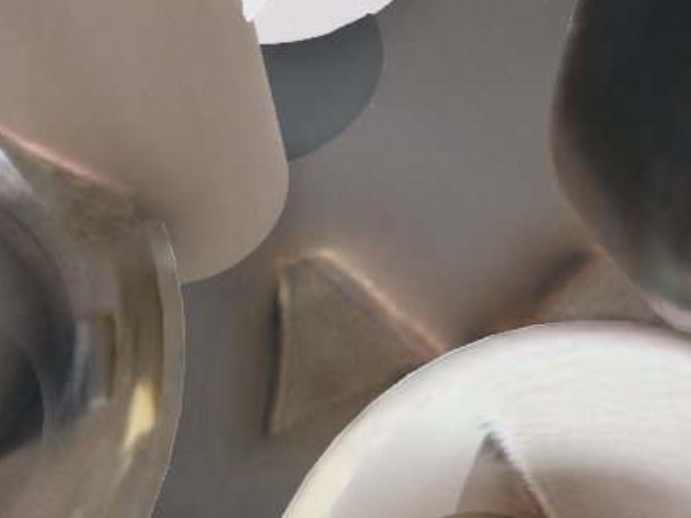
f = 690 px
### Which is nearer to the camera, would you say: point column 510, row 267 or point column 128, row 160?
point column 128, row 160

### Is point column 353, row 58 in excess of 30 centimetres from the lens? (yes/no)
no

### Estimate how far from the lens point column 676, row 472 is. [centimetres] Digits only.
9.8

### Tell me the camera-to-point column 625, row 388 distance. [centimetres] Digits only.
8.1

